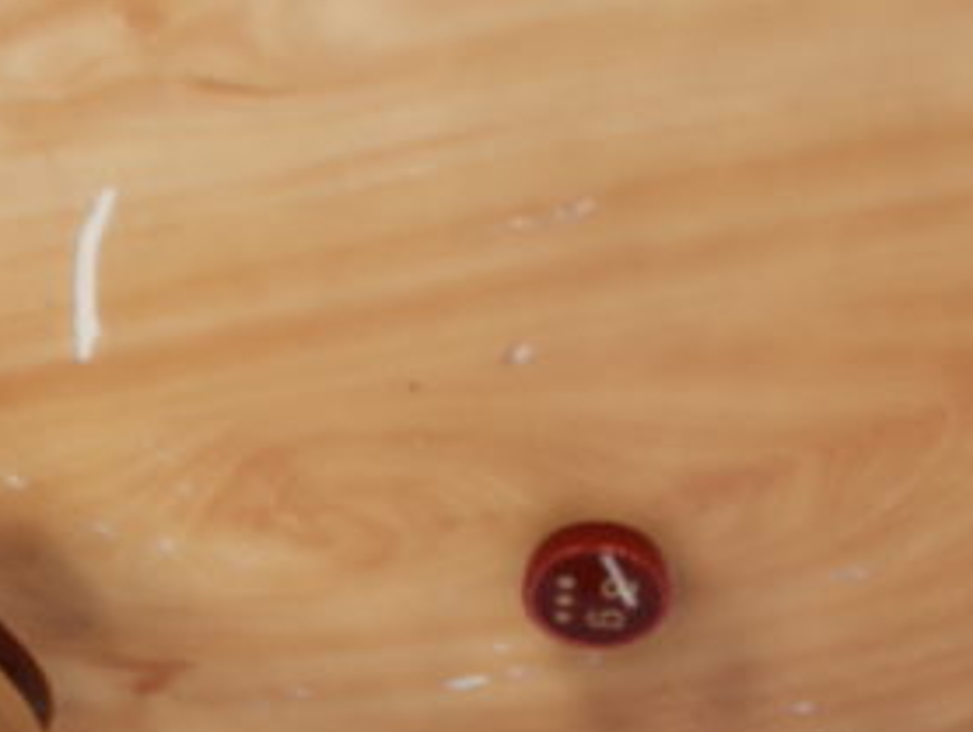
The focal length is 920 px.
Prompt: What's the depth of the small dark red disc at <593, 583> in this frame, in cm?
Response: 15.1

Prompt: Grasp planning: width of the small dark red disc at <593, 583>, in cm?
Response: 2.6

